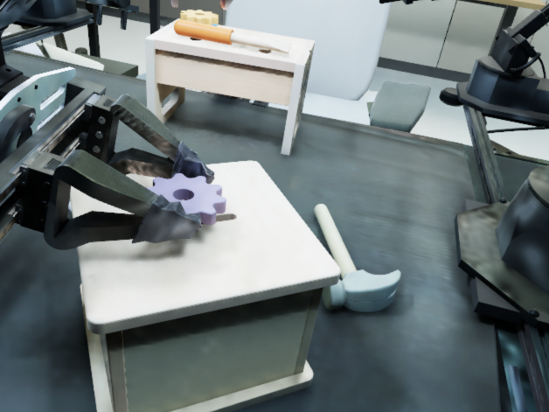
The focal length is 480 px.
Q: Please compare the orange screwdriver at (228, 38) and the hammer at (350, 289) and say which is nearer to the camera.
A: The hammer
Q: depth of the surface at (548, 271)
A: 42.8 cm
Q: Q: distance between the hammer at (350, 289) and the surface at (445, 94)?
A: 64.8 cm
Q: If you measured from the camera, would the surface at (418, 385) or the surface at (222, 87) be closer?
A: The surface at (418, 385)
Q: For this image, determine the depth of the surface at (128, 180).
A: 26.1 cm
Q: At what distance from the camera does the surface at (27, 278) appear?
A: 41.4 cm
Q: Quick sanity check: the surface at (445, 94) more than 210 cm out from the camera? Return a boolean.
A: False
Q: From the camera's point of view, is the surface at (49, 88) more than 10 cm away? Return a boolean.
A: True
